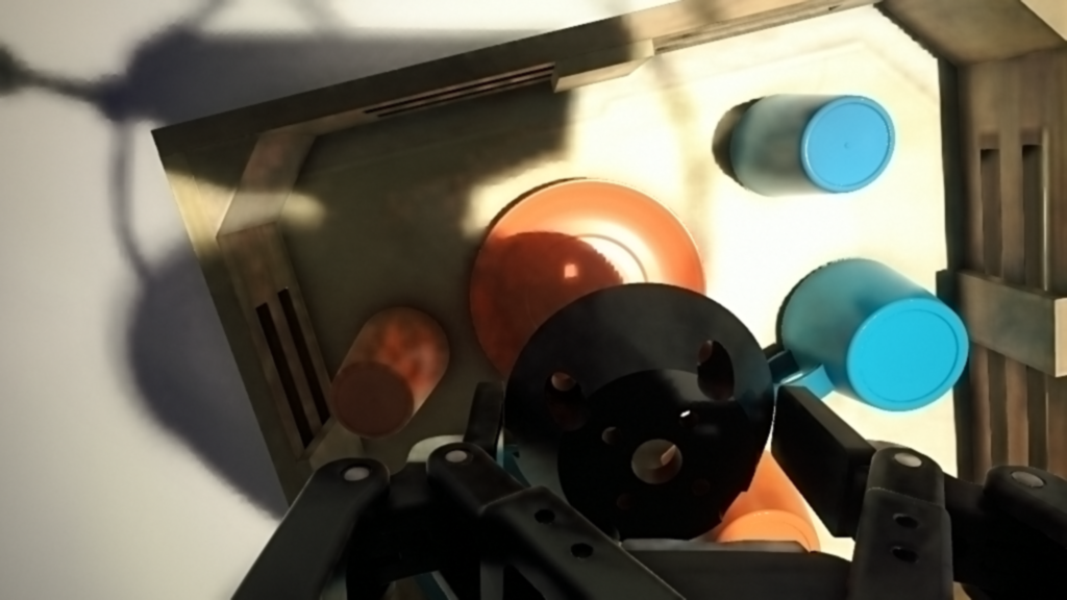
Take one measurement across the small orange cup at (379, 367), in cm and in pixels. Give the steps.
Real size ≈ 3.4 cm
Opposite edges: (350, 347), (425, 398)
Apparent size = sqrt((425 - 350)^2 + (398 - 347)^2) = 91 px
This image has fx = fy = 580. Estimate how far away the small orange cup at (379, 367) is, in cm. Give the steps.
Depth = focal length * real size / apparent size = 580 * 3.4 / 91 = 21.7 cm
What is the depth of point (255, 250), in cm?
22.3
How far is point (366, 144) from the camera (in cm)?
23.9
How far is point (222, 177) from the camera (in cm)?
19.3
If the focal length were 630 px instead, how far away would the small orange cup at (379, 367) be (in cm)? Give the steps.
Depth = focal length * real size / apparent size = 630 * 3.4 / 91 = 23.5 cm
